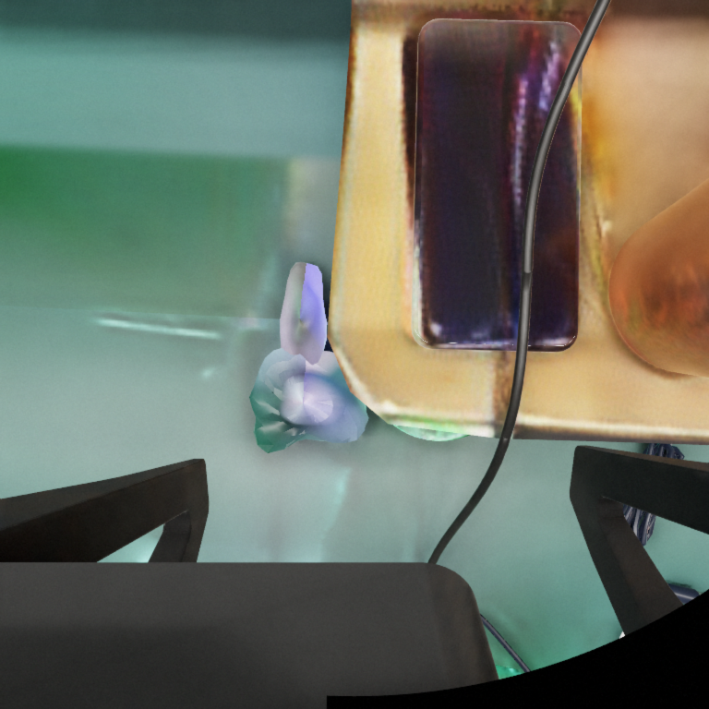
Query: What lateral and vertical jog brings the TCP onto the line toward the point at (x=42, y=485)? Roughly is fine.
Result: Left 0.18m, down 0.09m
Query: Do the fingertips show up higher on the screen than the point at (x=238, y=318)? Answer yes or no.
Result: No
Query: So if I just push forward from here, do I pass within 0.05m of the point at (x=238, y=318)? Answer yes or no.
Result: No
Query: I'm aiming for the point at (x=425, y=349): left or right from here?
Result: Right
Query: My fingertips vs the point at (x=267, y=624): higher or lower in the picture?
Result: Higher
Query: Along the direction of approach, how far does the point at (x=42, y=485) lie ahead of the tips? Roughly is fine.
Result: Approx. 0.16m
